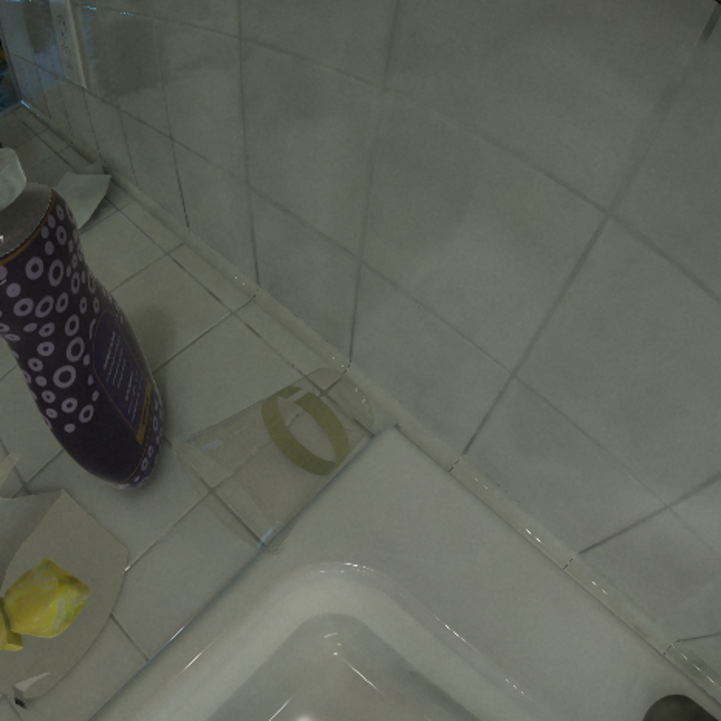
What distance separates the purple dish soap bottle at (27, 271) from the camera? 164 millimeters
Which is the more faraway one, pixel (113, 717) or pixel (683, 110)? pixel (113, 717)
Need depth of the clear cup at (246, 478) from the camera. 239 millimeters
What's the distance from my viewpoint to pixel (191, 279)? 429 millimeters
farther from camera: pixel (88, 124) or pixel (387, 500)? pixel (88, 124)
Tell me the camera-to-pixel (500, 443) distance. 294 millimeters
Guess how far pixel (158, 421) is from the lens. 329 millimeters
